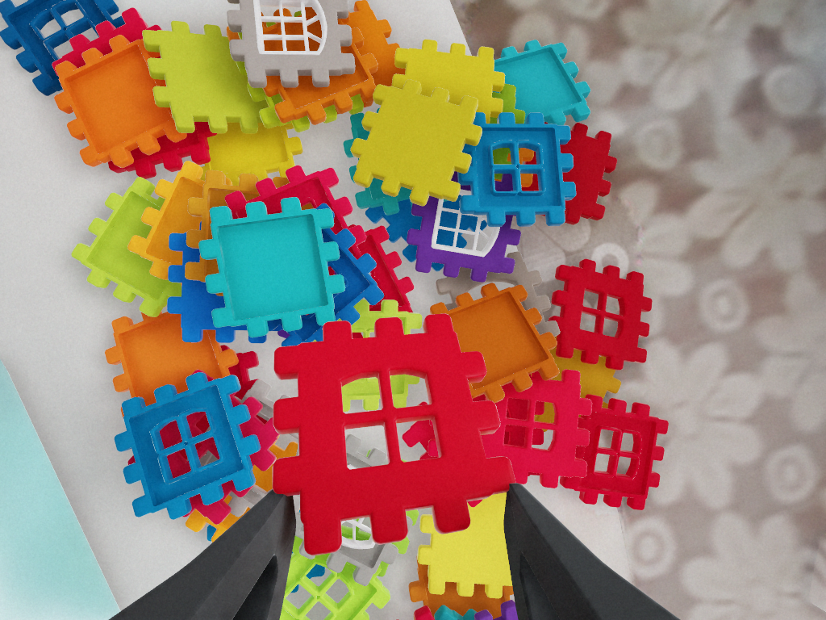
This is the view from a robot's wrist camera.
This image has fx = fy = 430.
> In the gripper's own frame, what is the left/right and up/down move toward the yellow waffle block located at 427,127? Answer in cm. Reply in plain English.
To center the yellow waffle block located at 427,127 on the tool axis, the gripper moves 1.2 cm to the right and 8.7 cm up.
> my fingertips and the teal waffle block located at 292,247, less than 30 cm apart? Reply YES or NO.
YES
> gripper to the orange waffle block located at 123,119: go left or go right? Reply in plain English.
In this image, the orange waffle block located at 123,119 sits on the gripper's left.
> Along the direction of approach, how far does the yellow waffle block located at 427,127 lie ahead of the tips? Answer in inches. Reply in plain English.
The gripper's remaining advance to be level with the yellow waffle block located at 427,127 is 5.4 in.
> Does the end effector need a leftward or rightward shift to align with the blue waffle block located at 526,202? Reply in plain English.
From the hand's current position, the blue waffle block located at 526,202 is to the right.
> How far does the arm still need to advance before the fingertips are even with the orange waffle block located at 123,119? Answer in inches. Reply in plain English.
The approach depth from the fingertips to the orange waffle block located at 123,119 is about 5.9 in.
